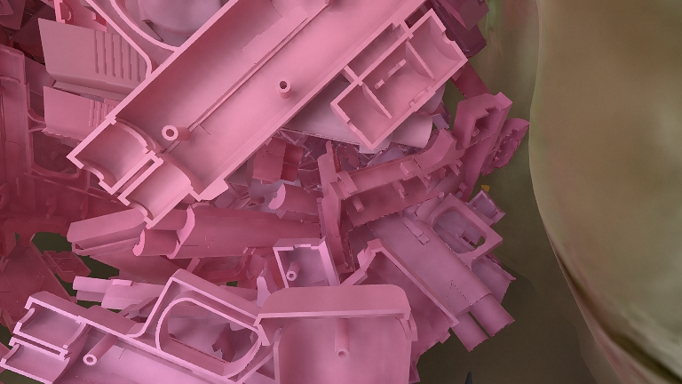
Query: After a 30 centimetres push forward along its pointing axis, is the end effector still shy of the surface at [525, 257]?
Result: nope
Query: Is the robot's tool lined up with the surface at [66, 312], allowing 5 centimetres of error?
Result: nope
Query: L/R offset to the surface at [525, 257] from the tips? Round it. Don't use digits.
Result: right: fourteen centimetres
